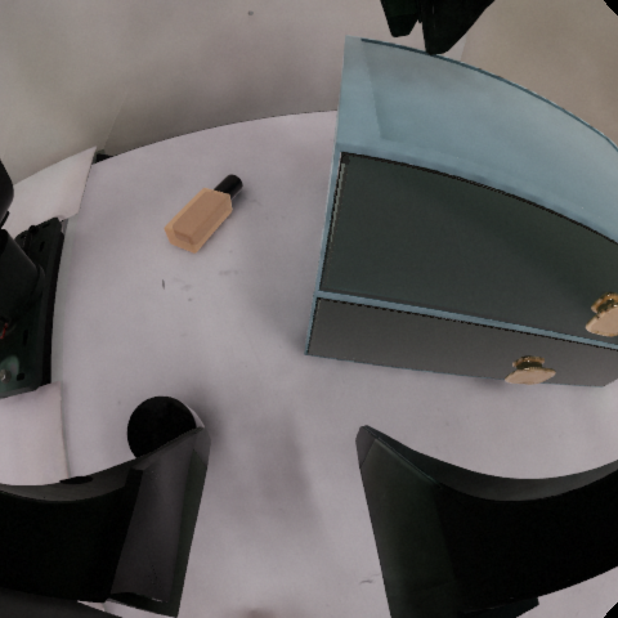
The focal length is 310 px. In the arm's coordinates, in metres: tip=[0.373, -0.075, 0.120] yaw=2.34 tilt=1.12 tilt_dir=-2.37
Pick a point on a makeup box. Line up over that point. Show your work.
Makeup box: pixel (478, 247)
Going straight down, the gripper lands at: (283, 443)
Gap right in the picture ≈ 0.074 m
Gap up in the picture ≈ 0.052 m
Picture right, in the arm's axes = (cos(yaw), sin(yaw)) = (cos(2.34), sin(2.34)) = (-0.696, 0.718)
Picture up, in the arm's axes = (-sin(yaw), cos(yaw)) = (-0.718, -0.696)
Move = gap right × picture right + gap up × picture up = 0.074 × (-0.696, 0.718) + 0.052 × (-0.718, -0.696) = (-0.089, 0.017) m
Target = tip + move = (0.373, -0.075) + (-0.089, 0.017) = (0.284, -0.058) m
Distance to move = √((-0.089)² + 0.017²) = 0.091 m
Lined up to begin with (within 0.02 m)? 0.091 ≥ 0.02, so no
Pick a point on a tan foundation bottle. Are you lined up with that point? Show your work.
Tan foundation bottle: pixel (188, 238)
Going straight down, the gripper lands at: (283, 443)
Gap right in the picture ≈ -0.081 m
Gap up in the picture ≈ 0.159 m
Picture right, in the arm's axes = (cos(yaw), sin(yaw)) = (cos(2.34), sin(2.34)) = (-0.696, 0.718)
Picture up, in the arm's axes = (-sin(yaw), cos(yaw)) = (-0.718, -0.696)
Move = gap right × picture right + gap up × picture up = -0.081 × (-0.696, 0.718) + 0.159 × (-0.718, -0.696) = (-0.058, -0.169) m
Target = tip + move = (0.373, -0.075) + (-0.058, -0.169) = (0.315, -0.244) m
Distance to move = √((-0.058)² + (-0.169)²) = 0.179 m
Lined up (within 0.02 m)? 0.179 ≥ 0.02, so no
